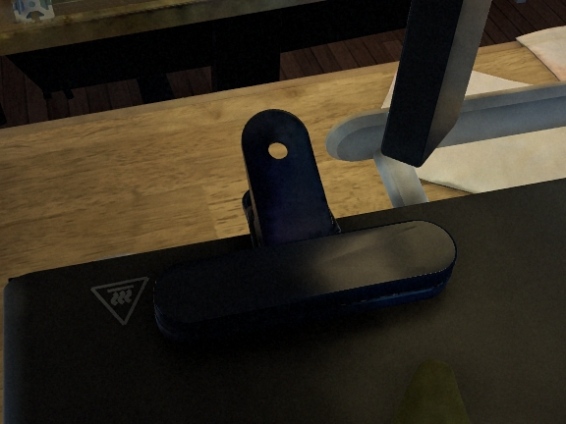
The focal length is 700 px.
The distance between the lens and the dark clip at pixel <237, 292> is eighteen centimetres.
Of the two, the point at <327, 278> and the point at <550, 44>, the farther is the point at <550, 44>.
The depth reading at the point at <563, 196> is twenty-three centimetres.
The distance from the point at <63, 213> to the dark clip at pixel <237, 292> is thirty-four centimetres.
